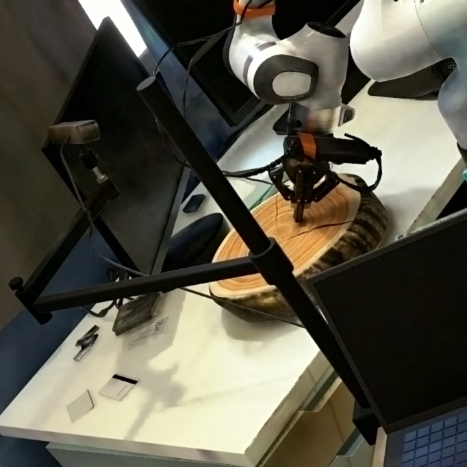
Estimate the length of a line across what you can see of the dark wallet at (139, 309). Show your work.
Actual size ≈ 10.4 cm
Endpoints: (113, 323), (162, 299)
Size in the image = sqrt((162 - 113)^2 + (323 - 299)^2) = 55 px
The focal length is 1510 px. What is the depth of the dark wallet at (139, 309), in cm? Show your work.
Distance = focal length * actual size / size in the image = 1510 * 10.4 / 55 = 285.5 cm
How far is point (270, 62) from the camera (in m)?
2.47
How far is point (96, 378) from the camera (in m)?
2.82
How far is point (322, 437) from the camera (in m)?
2.45
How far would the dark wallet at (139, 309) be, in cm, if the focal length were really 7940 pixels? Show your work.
Distance = focal length * actual size / size in the image = 7940 * 10.4 / 55 = 1501.4 cm
